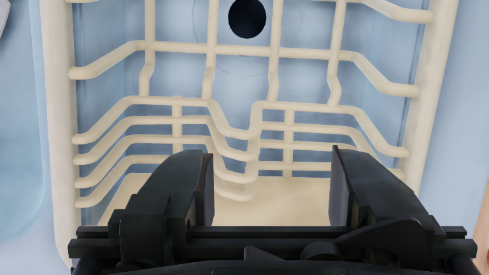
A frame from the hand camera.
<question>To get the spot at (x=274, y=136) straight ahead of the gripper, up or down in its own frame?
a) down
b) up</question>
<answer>a</answer>
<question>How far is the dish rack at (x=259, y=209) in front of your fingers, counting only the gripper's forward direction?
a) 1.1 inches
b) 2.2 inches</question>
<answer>a</answer>
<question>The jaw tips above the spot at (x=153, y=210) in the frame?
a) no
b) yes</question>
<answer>b</answer>
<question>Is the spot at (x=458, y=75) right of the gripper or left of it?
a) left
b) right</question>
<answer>b</answer>
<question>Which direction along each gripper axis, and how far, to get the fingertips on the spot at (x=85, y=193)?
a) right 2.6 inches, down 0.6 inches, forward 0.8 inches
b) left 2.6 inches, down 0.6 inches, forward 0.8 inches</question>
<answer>b</answer>
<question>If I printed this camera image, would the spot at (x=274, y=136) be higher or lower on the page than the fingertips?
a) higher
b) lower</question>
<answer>a</answer>
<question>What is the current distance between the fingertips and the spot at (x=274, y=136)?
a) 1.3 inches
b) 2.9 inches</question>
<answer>b</answer>
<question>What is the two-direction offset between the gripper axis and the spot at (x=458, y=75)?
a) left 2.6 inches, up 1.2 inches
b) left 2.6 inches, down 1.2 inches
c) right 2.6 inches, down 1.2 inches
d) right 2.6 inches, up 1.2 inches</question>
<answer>d</answer>
